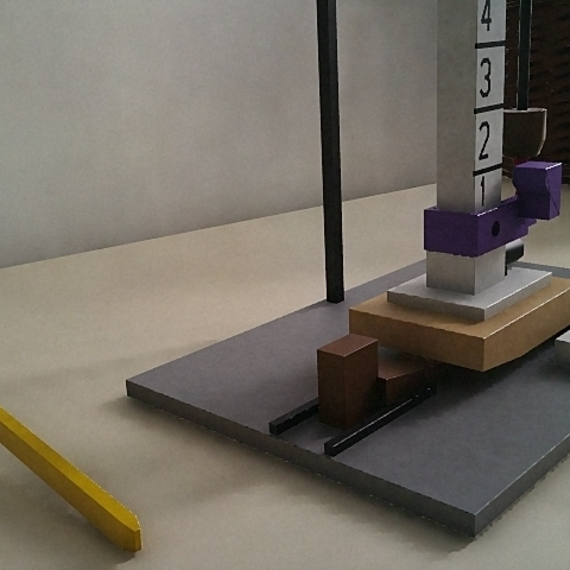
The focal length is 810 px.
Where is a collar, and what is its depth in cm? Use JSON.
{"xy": [472, 232], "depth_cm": 37.2}
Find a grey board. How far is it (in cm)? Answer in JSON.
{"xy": [476, 426], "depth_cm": 32.9}
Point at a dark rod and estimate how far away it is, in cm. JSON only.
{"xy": [524, 23], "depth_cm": 39.9}
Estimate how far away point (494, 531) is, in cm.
27.7
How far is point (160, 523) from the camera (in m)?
0.296
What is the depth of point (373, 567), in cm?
26.3
